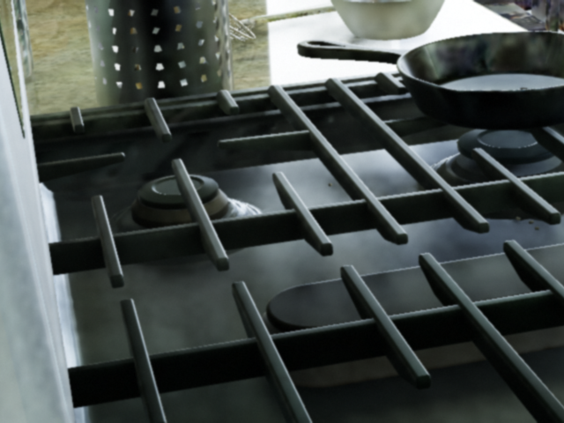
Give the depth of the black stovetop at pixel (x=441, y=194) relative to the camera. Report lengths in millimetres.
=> ~746 mm.
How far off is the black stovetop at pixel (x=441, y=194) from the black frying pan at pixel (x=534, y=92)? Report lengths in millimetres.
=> ~122 mm.
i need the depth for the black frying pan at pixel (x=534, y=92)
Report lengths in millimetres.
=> ~817 mm.
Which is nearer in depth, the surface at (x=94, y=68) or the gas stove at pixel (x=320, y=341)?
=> The gas stove at pixel (x=320, y=341).
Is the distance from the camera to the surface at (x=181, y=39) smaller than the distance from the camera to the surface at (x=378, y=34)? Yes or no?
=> Yes.
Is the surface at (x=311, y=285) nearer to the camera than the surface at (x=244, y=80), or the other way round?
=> The surface at (x=311, y=285).
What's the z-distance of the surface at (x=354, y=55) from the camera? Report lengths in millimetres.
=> ~952 mm.
